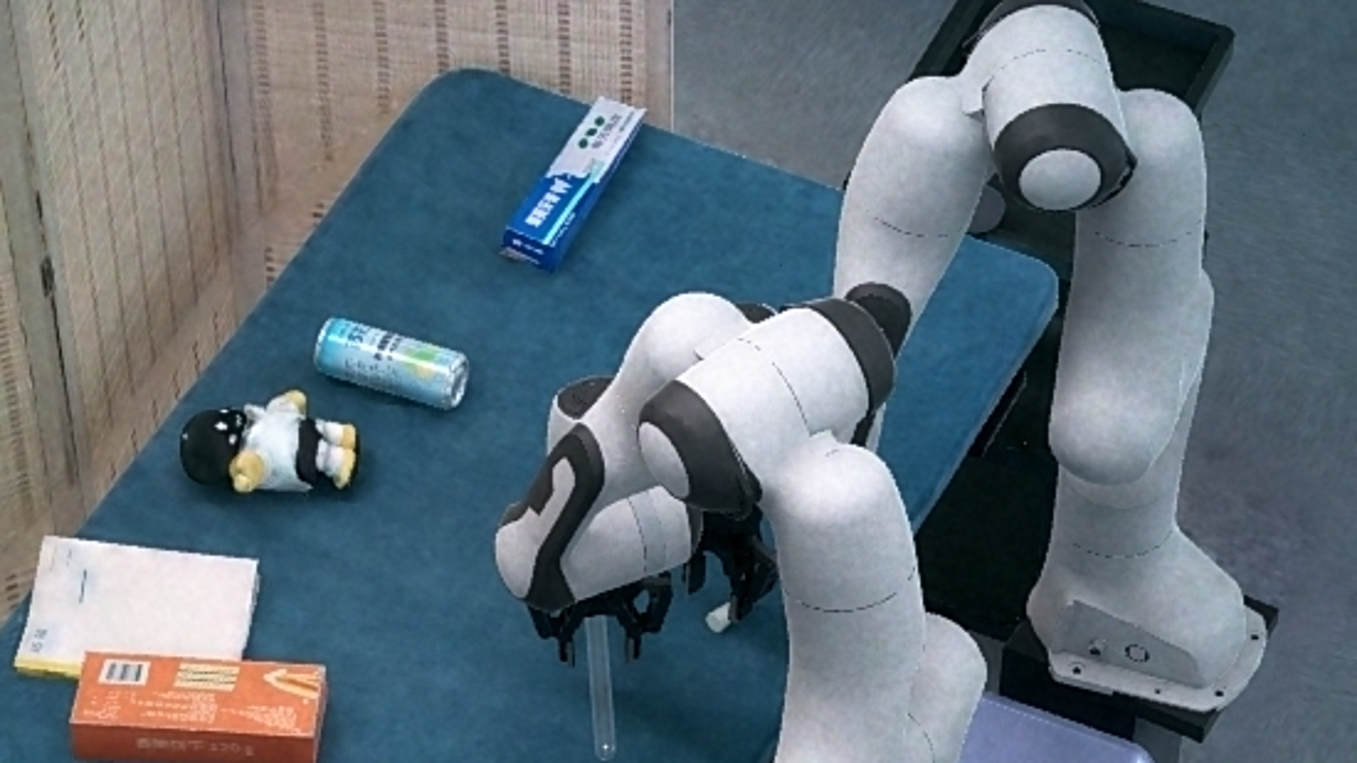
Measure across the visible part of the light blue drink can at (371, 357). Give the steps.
Actual span ≈ 15.1 cm
Edge pixels: (318, 342), (465, 384)
Span in the image = √((465 - 318)² + (384 - 342)²) = 153 px
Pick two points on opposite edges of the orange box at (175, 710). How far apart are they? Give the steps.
Actual span ≈ 22.9 cm
Edge pixels: (74, 704), (323, 720)
Span in the image = √((323 - 74)² + (720 - 704)²) = 250 px
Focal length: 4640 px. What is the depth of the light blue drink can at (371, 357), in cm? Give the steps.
Distance = focal length × actual span / span in the image = 4640 × 15.1 / 153 = 457.9 cm
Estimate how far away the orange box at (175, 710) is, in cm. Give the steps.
Distance = focal length × actual span / span in the image = 4640 × 22.9 / 250 = 425.0 cm
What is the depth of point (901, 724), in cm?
374.9
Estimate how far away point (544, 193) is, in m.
4.72
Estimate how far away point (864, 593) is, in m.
3.66
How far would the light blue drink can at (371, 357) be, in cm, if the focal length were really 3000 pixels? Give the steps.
Distance = focal length × actual span / span in the image = 3000 × 15.1 / 153 = 296.1 cm
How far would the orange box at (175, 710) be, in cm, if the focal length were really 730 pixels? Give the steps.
Distance = focal length × actual span / span in the image = 730 × 22.9 / 250 = 66.9 cm
